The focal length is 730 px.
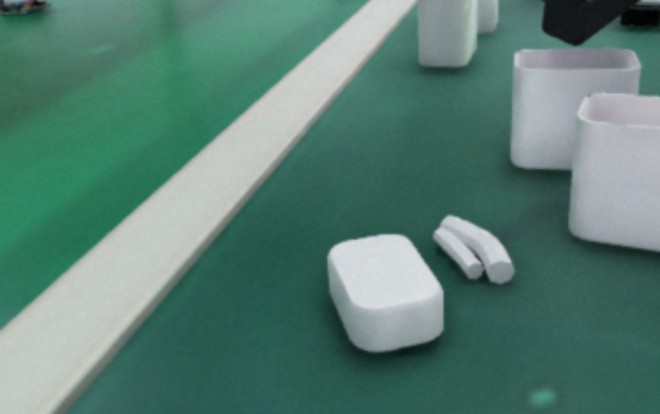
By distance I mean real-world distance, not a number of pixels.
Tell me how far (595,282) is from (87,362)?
0.493 feet

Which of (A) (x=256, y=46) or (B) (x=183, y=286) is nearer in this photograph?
(B) (x=183, y=286)

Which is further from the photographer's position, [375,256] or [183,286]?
[183,286]

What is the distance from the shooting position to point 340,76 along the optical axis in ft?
1.364

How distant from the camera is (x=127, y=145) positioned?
0.355 metres

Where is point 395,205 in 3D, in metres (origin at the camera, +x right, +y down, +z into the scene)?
(0.025, -0.001, 0.280)

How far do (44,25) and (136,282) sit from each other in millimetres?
473

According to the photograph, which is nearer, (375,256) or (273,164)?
(375,256)

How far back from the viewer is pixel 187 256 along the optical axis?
9.78 inches

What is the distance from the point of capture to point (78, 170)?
332 millimetres

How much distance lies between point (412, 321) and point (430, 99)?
207 mm

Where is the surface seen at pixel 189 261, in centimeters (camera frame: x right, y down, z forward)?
(-4.8, 1.8, 24.9)

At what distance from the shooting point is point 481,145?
0.325 m

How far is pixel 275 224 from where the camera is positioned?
27.2cm

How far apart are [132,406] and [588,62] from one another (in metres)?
0.220

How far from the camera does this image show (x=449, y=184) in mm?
293

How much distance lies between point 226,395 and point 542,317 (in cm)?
9.1

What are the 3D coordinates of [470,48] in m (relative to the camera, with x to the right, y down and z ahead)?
(0.083, -0.094, 0.431)

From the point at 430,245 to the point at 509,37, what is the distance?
0.272 meters

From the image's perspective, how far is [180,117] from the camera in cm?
38.6

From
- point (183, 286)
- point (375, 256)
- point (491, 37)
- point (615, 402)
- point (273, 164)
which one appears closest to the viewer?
point (615, 402)

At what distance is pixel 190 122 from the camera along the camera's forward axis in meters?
0.378

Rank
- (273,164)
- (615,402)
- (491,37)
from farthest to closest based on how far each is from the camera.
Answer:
(491,37) > (273,164) > (615,402)
